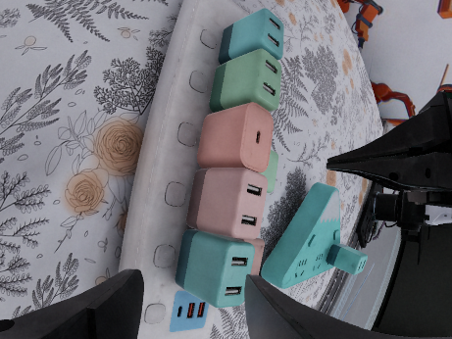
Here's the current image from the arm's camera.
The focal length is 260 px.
Compared with the jaws, the salmon plug at pixel column 226, row 137 is off to the right.
To bring the tool in line with the teal plug at pixel column 344, row 260, nudge it right.
With respect to the fingers, the pink plug at pixel column 239, row 207 is located on the right.
The teal triangular power strip at pixel column 313, row 238 is located 20.5 centimeters from the end effector's fingertips.
The white power strip at pixel column 188, row 53 lies roughly 15.1 centimeters from the fingertips.
Ignoring sideways offset, the pink plug at pixel column 239, row 207 is ahead of the fingertips along the tool axis by 4.6 centimeters.
Measured against the claw, the green plug at pixel column 252, row 84 lies right.
